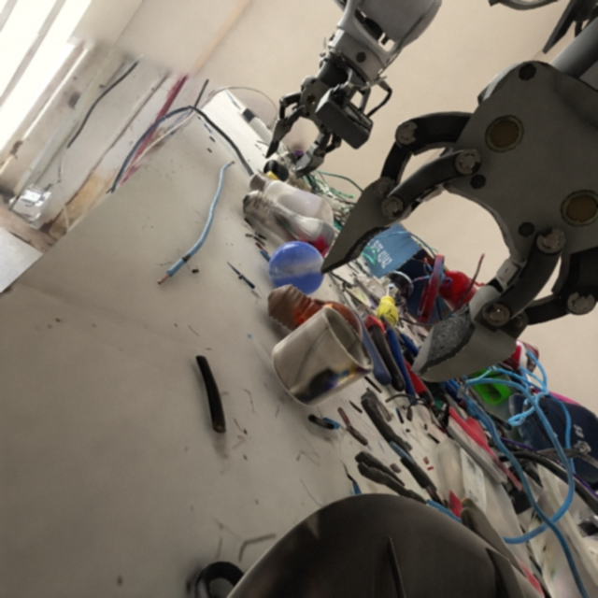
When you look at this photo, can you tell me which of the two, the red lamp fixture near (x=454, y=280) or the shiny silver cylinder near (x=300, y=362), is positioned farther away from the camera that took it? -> red lamp fixture
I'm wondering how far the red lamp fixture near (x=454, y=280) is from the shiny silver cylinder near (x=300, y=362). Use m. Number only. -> 0.508
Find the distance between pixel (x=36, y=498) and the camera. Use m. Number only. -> 0.094
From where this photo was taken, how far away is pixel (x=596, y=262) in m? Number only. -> 0.150
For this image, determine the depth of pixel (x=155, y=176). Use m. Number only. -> 0.300
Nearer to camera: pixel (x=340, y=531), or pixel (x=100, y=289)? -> pixel (x=340, y=531)
